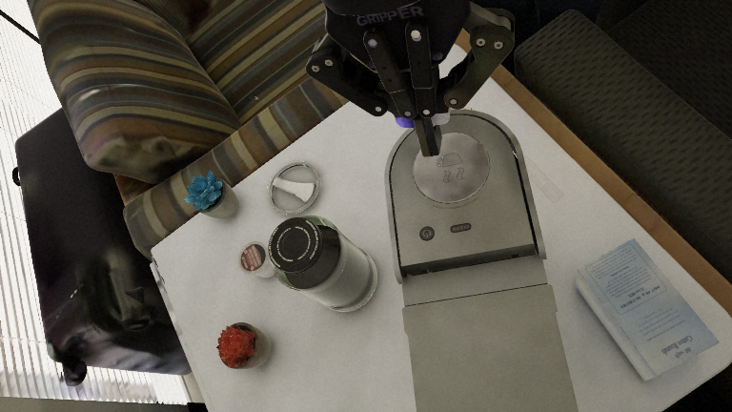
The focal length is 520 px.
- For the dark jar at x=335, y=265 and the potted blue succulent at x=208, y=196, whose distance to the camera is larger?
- The potted blue succulent is deeper.
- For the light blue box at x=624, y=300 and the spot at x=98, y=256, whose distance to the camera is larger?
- The spot at x=98, y=256 is deeper.
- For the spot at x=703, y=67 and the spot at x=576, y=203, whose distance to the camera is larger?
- The spot at x=703, y=67 is deeper.
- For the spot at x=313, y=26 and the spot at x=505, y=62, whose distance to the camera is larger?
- The spot at x=505, y=62 is deeper.
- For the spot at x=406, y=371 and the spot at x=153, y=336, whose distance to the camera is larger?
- The spot at x=153, y=336 is deeper.
